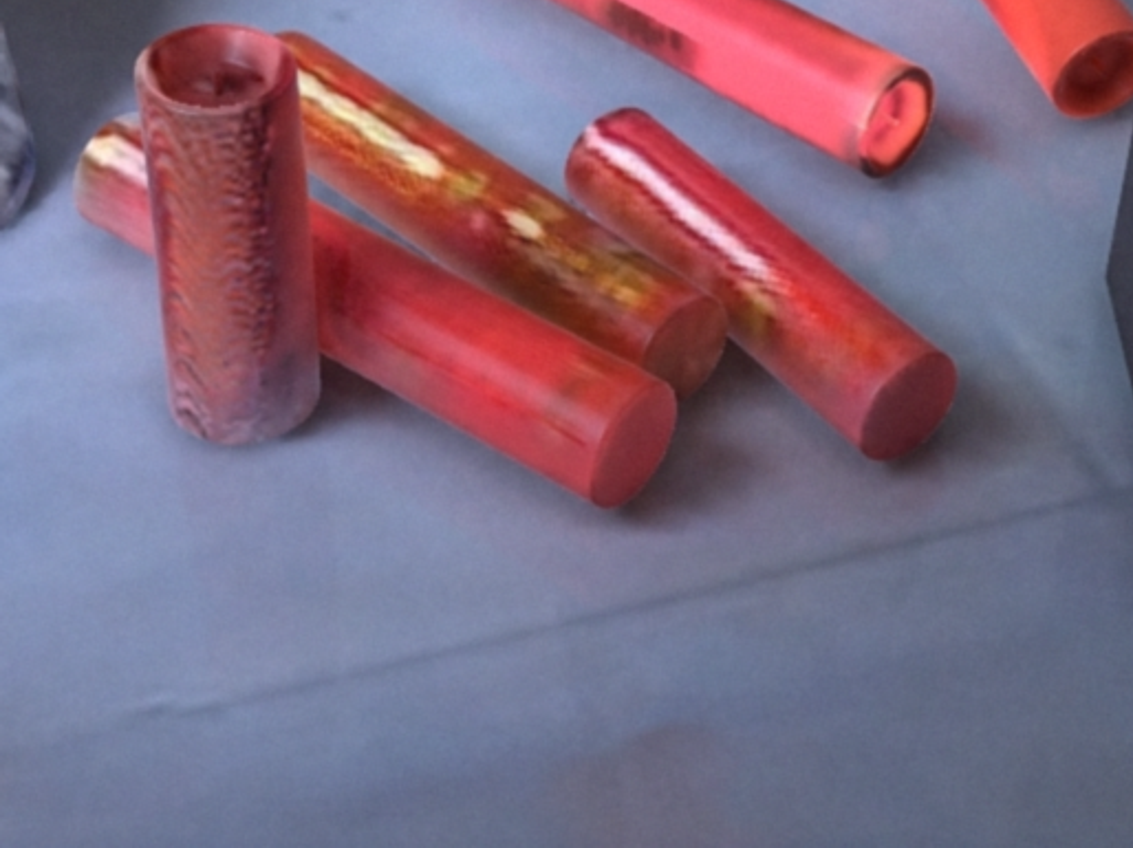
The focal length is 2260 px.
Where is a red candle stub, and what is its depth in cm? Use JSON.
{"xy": [228, 128], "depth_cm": 54.4}
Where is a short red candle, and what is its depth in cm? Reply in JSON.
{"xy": [869, 342], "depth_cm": 59.3}
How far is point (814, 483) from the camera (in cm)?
59.7
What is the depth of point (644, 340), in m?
0.597
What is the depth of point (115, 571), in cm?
56.1
